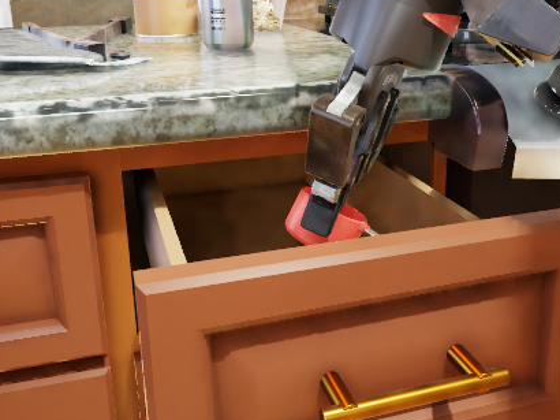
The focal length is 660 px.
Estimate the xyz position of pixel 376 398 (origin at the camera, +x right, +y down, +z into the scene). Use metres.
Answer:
(0.051, 0.099, 0.354)

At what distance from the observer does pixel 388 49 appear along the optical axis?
1.252ft

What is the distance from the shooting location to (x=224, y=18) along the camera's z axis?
679 millimetres

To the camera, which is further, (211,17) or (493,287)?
(211,17)

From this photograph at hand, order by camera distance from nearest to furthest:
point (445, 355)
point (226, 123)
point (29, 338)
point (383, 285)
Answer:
point (383, 285)
point (445, 355)
point (226, 123)
point (29, 338)

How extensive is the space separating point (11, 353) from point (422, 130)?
1.244ft

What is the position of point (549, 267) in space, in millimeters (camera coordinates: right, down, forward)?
(162, 34, 395)

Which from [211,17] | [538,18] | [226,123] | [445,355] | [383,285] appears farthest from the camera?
[211,17]

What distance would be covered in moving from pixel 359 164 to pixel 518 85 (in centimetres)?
20.6

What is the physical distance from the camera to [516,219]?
39.3 cm

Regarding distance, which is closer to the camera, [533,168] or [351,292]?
[351,292]

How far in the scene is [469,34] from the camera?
2.055ft

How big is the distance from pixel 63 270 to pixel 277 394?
0.22 metres

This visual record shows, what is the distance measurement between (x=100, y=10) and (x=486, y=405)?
845 mm

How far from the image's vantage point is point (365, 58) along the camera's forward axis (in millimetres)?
386

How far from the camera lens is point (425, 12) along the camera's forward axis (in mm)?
375

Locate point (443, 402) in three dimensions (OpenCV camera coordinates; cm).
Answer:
(10.2, 11.9, 41.8)

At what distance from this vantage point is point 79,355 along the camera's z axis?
53.8 cm

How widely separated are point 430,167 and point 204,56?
0.25 meters

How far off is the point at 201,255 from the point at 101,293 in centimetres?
14.0

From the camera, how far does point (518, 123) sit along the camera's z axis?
51.9 cm

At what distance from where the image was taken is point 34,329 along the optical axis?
1.719 feet

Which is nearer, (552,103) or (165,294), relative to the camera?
(165,294)
